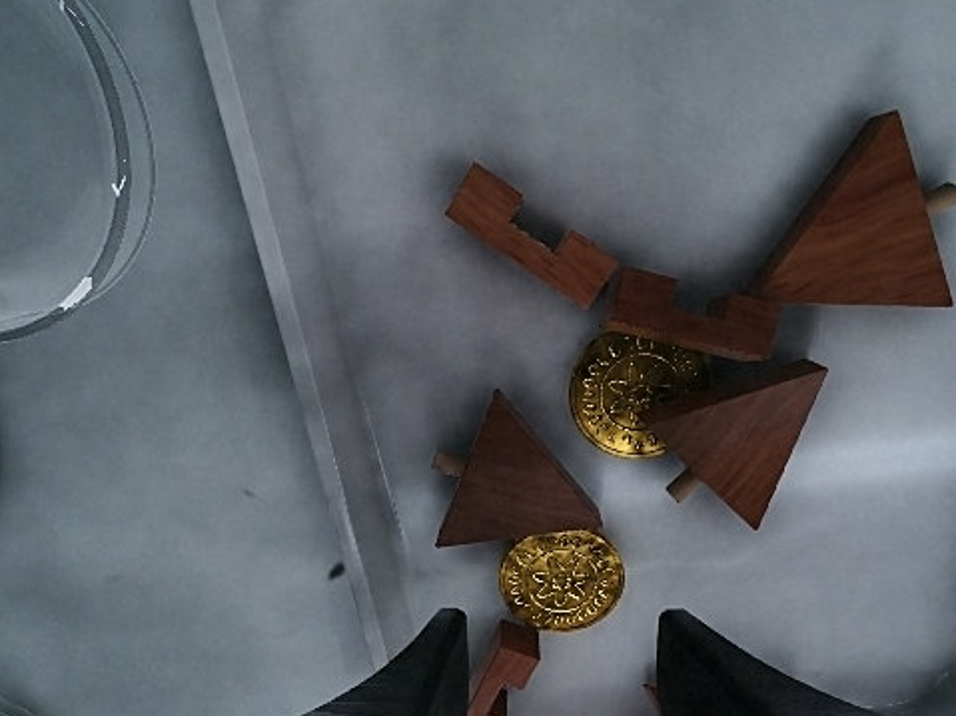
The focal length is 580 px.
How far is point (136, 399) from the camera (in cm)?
15.0
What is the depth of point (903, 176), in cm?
11.8
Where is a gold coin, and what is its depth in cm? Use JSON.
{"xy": [551, 565], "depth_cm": 15.9}
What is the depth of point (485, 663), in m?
0.17
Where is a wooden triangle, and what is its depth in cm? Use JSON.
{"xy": [745, 465], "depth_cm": 13.9}
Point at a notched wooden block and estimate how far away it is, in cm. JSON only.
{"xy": [743, 336], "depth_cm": 12.5}
